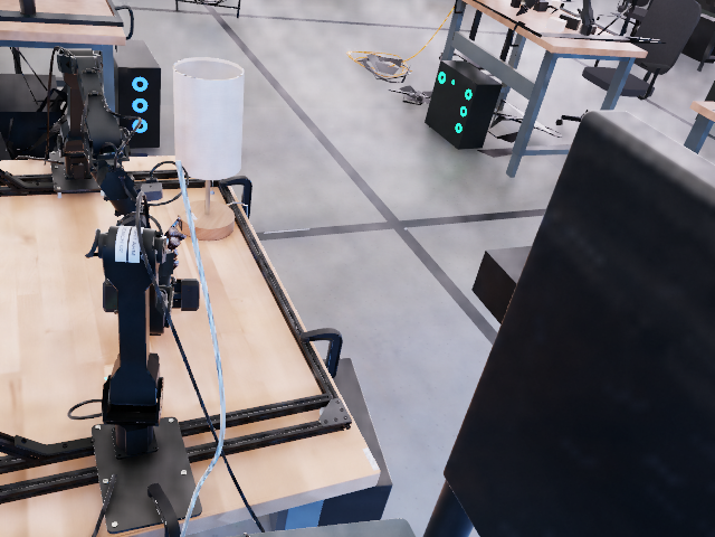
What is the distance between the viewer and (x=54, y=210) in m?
1.65

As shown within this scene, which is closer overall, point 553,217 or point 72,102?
point 553,217

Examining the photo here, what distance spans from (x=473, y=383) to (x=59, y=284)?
173.2 cm

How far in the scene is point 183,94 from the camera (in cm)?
145.3

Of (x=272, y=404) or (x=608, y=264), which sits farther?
(x=272, y=404)

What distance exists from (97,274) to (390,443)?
1.27 meters

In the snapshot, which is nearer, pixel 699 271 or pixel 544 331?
pixel 699 271

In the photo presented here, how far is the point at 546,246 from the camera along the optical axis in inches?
16.32

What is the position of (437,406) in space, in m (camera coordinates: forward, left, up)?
(2.539, -0.307, -0.530)

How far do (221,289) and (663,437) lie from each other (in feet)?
4.14

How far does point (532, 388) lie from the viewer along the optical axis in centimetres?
44.0

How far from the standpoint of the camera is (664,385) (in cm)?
34.3

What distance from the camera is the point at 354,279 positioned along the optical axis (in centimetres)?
311.9

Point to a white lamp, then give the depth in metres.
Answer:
(215, 107), 1.462 metres

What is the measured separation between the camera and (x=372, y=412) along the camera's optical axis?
8.047 ft

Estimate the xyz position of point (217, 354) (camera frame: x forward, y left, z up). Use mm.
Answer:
(742, 157, -96)

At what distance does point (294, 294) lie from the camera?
9.635ft

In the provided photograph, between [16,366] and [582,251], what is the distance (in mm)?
1148
